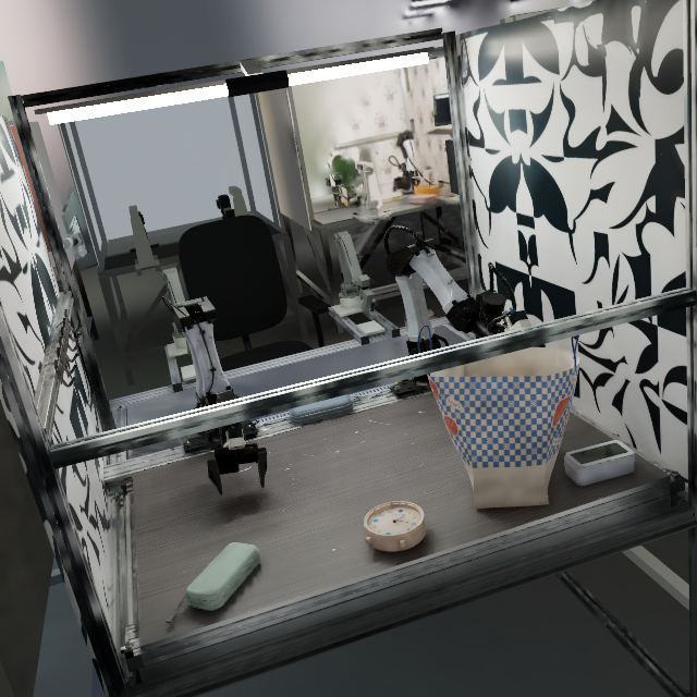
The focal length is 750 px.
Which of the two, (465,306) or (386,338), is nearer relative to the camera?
(465,306)

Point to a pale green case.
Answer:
(220, 590)

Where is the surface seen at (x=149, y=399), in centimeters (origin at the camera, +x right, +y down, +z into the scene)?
(-65.4, 16.7, 247.1)

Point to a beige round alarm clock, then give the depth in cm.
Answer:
(388, 517), 154.2 cm

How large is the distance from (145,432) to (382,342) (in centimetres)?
151.5

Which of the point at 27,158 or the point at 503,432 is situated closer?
the point at 503,432

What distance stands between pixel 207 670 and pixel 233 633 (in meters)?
0.076

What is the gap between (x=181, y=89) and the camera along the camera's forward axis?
1.992 m

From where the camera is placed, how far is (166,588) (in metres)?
1.484

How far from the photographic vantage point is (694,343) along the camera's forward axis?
4.765ft

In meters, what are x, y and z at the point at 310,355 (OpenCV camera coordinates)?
(-0.131, 0.025, 2.623)

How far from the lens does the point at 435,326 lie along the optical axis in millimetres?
2711

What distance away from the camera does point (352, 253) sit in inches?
109.21

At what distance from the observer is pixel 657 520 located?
1.556 m

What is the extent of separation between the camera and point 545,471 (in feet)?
5.034

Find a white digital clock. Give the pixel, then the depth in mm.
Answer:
[597,467], 1579 mm

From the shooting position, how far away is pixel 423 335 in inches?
83.04

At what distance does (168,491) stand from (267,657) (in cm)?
59.6

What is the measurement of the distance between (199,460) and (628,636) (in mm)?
1229

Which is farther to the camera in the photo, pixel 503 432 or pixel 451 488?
pixel 451 488
